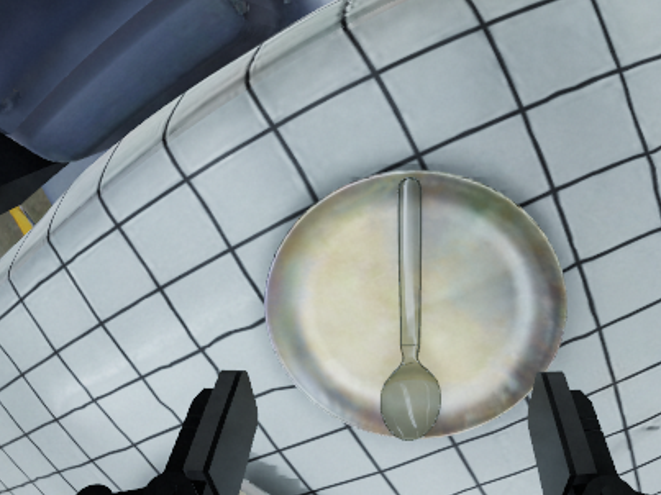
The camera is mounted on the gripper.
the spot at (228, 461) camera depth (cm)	11.7
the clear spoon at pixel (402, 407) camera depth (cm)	23.7
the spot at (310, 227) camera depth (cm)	21.2
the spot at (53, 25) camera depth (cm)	31.1
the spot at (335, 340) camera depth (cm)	23.5
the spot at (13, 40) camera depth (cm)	28.7
